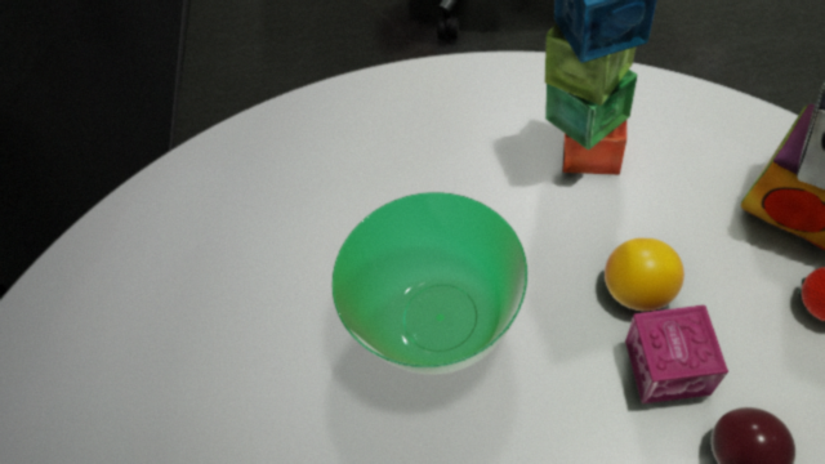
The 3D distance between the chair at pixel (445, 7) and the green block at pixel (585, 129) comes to 126.4 cm.
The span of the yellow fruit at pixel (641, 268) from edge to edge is 6.1 cm.
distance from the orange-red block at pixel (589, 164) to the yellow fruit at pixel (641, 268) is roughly 14.5 cm
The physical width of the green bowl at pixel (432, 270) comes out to 15.0 cm.
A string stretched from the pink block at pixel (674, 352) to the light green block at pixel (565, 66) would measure 23.7 cm.
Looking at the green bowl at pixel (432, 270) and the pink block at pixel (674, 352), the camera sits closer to the pink block.
